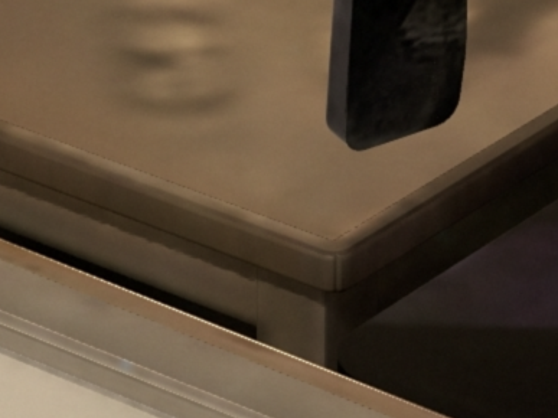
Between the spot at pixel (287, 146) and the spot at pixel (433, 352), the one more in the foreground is the spot at pixel (433, 352).
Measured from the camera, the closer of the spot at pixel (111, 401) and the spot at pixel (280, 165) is the spot at pixel (111, 401).
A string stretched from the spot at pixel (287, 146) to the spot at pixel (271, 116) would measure 0.04 meters.
